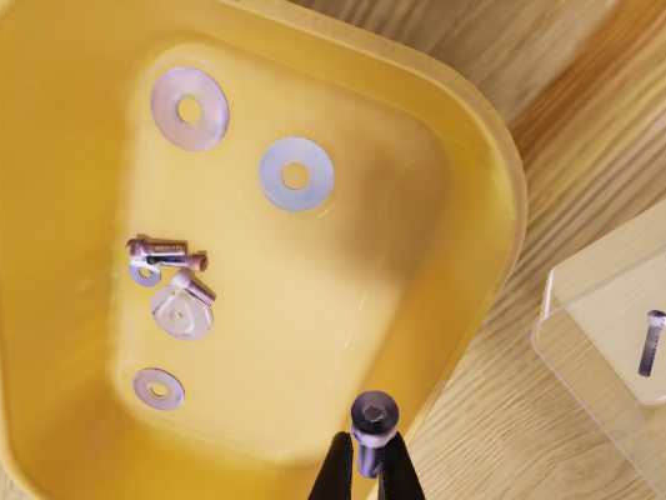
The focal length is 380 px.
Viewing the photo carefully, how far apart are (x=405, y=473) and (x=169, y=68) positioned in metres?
0.162

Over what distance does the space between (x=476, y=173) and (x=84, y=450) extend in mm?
241

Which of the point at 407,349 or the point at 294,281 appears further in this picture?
the point at 294,281

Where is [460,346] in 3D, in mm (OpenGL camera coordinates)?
(40, -31, -119)

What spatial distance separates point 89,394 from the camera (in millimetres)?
220

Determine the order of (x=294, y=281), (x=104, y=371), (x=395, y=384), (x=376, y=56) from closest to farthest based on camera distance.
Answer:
(x=376, y=56) → (x=395, y=384) → (x=294, y=281) → (x=104, y=371)

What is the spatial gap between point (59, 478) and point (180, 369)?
7.2cm

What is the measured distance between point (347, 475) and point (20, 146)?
5.46 inches

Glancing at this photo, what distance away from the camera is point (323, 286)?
187 millimetres

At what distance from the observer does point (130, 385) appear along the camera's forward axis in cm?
23.5

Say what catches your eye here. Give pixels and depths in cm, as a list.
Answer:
- bolt [180,283]: 18.8 cm
- blue washer [313,199]: 16.7 cm

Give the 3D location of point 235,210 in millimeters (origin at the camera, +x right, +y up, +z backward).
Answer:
(-44, 18, -177)

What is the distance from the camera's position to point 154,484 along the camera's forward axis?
0.709 ft

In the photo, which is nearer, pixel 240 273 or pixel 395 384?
pixel 395 384

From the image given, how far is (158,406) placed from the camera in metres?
0.237

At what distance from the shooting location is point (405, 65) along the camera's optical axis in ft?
0.293

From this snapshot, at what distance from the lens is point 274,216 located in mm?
176

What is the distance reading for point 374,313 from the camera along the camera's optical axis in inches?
7.43
